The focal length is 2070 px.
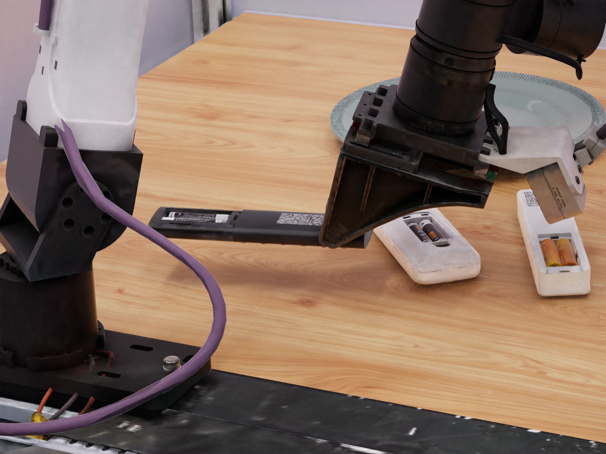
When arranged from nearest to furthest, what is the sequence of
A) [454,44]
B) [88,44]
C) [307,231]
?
[88,44], [454,44], [307,231]

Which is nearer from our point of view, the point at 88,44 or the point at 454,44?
the point at 88,44

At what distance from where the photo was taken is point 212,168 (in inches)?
64.63

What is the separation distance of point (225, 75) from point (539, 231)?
0.493 metres

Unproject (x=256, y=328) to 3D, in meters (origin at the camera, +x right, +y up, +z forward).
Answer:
(-0.031, -0.067, 1.368)

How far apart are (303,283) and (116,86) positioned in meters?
0.263

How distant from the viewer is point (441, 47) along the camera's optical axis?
1315 millimetres

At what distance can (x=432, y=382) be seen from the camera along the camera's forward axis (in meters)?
1.287

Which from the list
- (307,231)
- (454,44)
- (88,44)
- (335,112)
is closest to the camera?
(88,44)

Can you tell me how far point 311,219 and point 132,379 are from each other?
0.703 ft

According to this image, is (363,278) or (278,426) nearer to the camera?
(278,426)

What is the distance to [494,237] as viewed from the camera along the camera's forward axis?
1.493 metres

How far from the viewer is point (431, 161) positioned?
4.586 ft

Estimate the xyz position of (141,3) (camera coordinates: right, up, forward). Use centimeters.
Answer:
(-9.5, 13.2, 121.8)

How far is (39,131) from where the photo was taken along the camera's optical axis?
4.050 feet

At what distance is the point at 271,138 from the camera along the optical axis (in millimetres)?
1699

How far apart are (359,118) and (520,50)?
0.372ft

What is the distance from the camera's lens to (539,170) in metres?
1.332

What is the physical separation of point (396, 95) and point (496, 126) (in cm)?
7.6

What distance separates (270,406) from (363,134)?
19.3 centimetres

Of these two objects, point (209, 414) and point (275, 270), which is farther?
point (275, 270)

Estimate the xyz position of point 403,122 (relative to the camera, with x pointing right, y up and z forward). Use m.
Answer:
(0.065, 0.068, 1.343)

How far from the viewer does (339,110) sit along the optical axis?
5.561 feet
